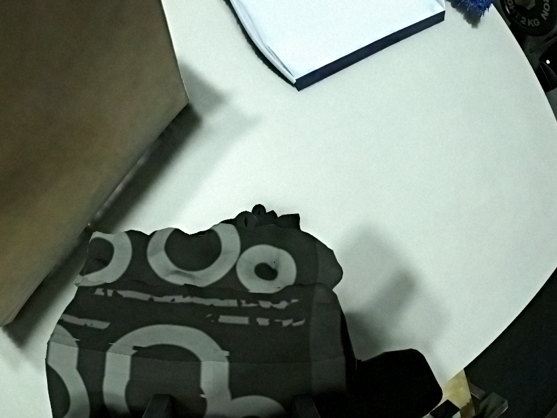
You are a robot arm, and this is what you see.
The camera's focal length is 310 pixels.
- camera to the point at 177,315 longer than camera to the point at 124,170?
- no
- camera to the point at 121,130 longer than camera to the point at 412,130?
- no
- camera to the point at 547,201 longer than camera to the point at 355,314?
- yes
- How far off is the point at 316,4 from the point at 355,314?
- 11.8 inches
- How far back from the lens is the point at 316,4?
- 10.6 inches
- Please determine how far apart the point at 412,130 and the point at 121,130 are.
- 10.1 inches
